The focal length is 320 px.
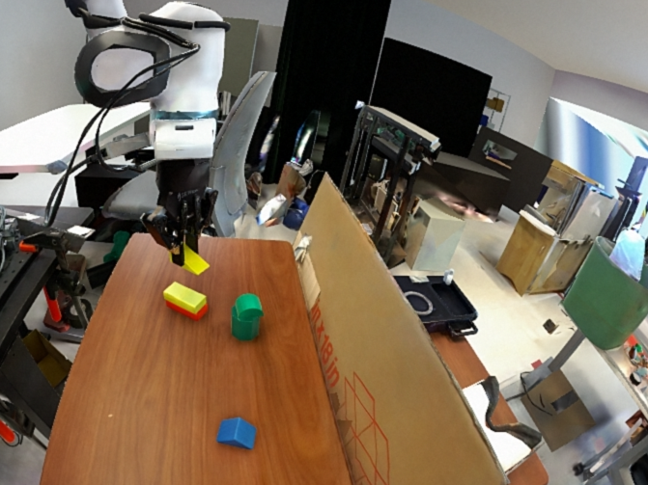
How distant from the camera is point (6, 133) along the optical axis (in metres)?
0.820

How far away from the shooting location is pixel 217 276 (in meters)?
0.521

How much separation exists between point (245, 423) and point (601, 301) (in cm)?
109.8

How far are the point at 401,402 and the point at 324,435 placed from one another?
0.108 meters

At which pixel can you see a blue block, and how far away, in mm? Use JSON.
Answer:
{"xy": [239, 428], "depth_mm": 284}

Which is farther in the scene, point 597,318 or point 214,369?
point 597,318

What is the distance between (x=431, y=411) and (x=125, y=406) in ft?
1.074

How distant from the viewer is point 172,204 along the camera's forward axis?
375 millimetres

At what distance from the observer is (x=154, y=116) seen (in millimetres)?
309

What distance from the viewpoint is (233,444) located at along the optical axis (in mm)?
276

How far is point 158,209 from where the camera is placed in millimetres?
363

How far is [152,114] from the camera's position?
12.34 inches

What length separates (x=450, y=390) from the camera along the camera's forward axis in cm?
22.2

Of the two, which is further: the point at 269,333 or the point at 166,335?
the point at 269,333

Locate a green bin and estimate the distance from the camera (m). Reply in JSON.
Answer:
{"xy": [595, 310], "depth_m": 0.766}

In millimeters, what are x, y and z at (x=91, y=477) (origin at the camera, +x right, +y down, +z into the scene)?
(-234, 239, 192)

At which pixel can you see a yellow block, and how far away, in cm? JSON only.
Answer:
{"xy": [191, 257], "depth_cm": 44.9}

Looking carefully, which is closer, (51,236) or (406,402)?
(406,402)

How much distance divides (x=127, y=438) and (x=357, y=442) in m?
0.258

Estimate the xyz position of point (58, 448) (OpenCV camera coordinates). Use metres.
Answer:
(-0.285, 0.223, 0.200)
